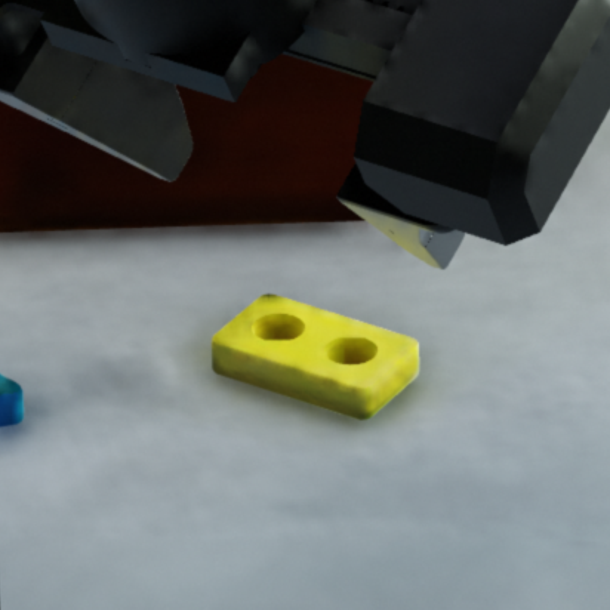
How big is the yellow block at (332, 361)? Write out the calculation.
Actual size ~ 4.7 cm
Opposite edges: (222, 327), (406, 385)
Apparent size = sqrt((406 - 222)**2 + (385 - 327)**2) = 193 px
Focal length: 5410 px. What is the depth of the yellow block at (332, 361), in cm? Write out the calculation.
Depth = focal length * actual size / apparent size = 5410 * 4.7 / 193 = 131.7 cm
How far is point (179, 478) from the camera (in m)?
1.261
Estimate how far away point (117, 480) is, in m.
1.261
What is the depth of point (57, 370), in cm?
130.3
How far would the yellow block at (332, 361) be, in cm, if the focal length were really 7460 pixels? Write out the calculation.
Depth = focal length * actual size / apparent size = 7460 * 4.7 / 193 = 181.7 cm
